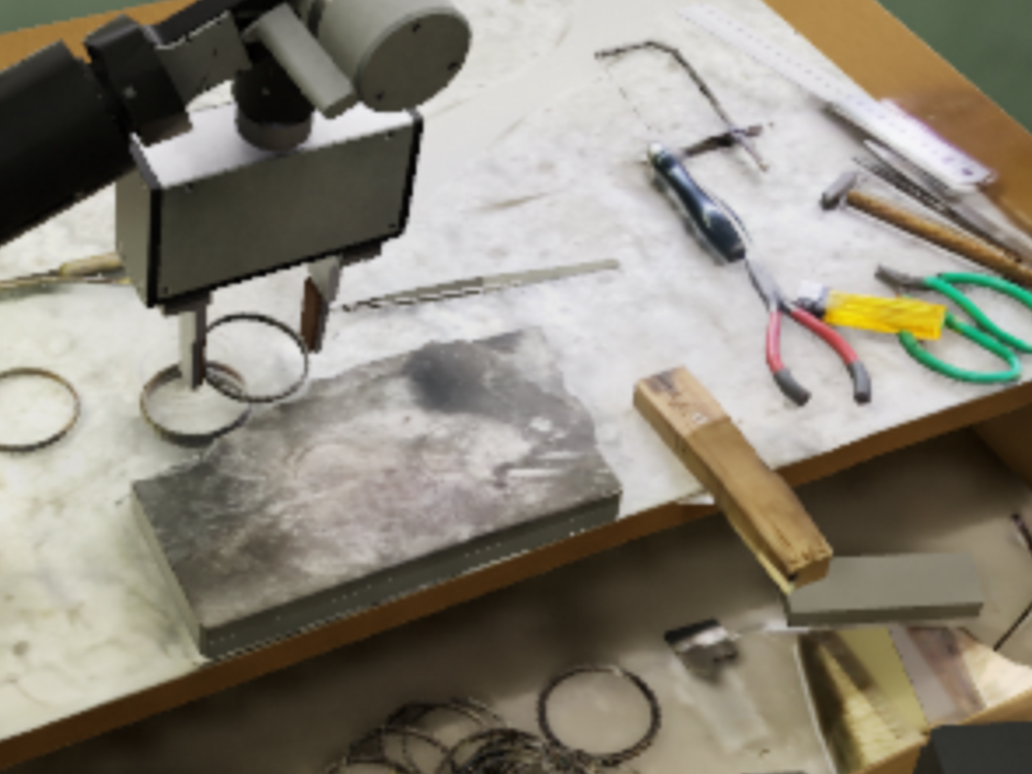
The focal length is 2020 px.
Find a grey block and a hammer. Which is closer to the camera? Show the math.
Grey block: pixel (435, 443), depth ≈ 110.5 cm
Hammer: pixel (967, 250), depth ≈ 130.3 cm
Compare the depths: 110.5 < 130.3
Answer: grey block
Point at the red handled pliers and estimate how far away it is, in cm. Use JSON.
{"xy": [781, 302], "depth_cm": 124.9}
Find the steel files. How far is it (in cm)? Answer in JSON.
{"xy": [988, 225], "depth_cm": 133.3}
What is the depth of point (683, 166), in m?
1.341
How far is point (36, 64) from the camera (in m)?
0.807
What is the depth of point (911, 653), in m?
1.205
